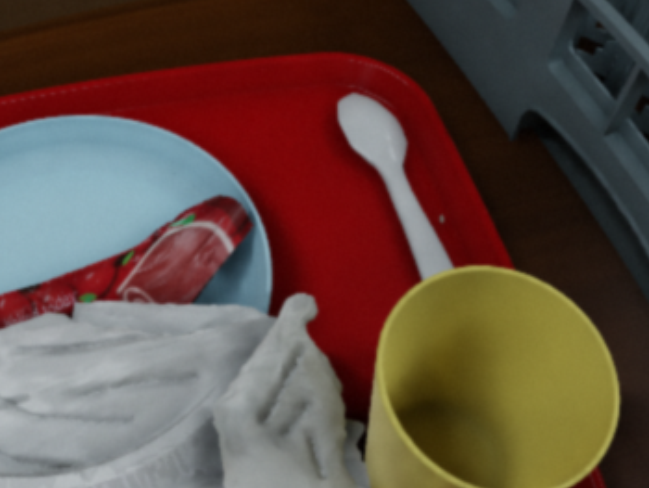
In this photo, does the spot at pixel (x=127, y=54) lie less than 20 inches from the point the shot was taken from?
Yes.
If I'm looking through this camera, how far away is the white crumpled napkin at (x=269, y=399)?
9.7 inches.
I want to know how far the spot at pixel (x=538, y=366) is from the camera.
9.5 inches.
